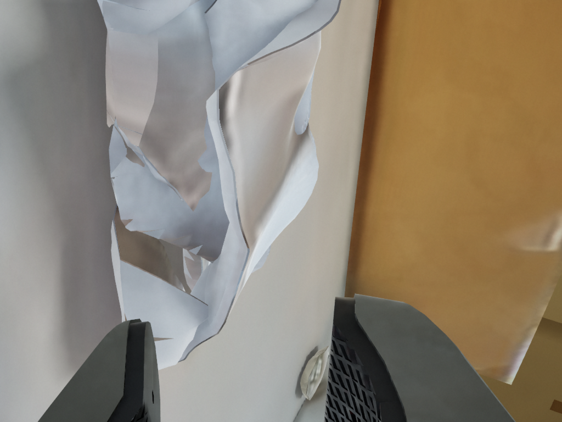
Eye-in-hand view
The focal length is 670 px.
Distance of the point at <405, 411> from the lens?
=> 6.7 centimeters
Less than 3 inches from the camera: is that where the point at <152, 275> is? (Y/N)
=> N
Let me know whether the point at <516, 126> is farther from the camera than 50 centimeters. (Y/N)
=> N
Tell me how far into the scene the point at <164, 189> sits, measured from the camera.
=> 12.8 centimeters
